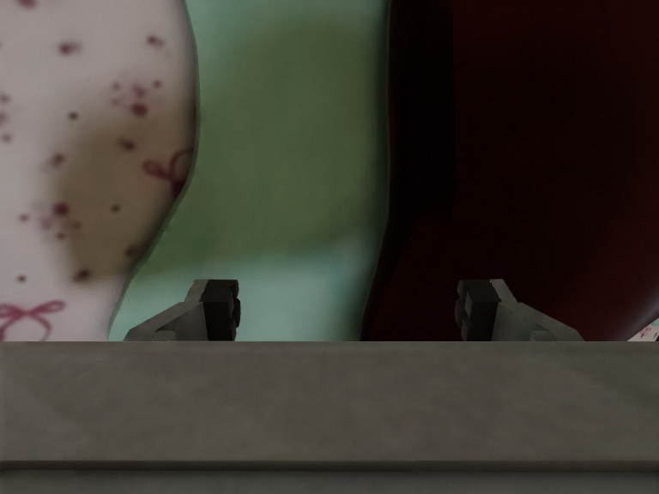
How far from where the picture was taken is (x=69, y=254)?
0.19 meters

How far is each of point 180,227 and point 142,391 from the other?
9.7cm

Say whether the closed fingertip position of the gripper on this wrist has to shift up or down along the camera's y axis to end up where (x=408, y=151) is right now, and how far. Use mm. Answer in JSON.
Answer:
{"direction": "up", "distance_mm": 55}

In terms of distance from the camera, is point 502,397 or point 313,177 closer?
point 502,397

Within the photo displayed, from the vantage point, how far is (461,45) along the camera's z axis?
0.17 metres

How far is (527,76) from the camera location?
177 mm

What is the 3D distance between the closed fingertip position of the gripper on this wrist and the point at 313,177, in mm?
62

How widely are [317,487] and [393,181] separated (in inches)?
5.63

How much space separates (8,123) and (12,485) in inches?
4.66

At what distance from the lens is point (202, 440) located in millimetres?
97

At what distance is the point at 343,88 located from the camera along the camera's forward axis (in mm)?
205

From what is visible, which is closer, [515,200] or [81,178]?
[81,178]

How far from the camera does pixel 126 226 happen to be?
7.57 inches

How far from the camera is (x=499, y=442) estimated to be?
0.10 metres

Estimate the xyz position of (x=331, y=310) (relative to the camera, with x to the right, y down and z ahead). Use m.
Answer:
(0.001, 0.033, 0.254)

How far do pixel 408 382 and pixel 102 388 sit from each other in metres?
0.07

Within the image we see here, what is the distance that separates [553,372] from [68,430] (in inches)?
4.16

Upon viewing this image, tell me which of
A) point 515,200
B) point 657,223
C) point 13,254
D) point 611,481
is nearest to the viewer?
point 611,481

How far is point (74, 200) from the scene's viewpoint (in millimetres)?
179

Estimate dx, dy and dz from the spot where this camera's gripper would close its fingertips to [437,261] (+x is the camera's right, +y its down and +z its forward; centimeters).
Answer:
(4.0, -1.1, 3.5)

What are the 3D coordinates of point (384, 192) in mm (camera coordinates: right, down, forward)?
(27, -26, 238)

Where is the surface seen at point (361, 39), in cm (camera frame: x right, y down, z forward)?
(1.3, -8.4, 20.0)

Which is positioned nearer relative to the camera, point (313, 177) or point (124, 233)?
point (124, 233)

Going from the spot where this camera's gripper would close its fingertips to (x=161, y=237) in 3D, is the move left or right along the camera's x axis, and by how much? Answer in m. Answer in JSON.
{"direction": "left", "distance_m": 0.073}

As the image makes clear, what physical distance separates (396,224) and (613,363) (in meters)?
0.11

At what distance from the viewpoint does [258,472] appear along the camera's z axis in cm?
9.3

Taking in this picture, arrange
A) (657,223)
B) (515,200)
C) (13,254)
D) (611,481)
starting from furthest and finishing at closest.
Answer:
(657,223) → (515,200) → (13,254) → (611,481)
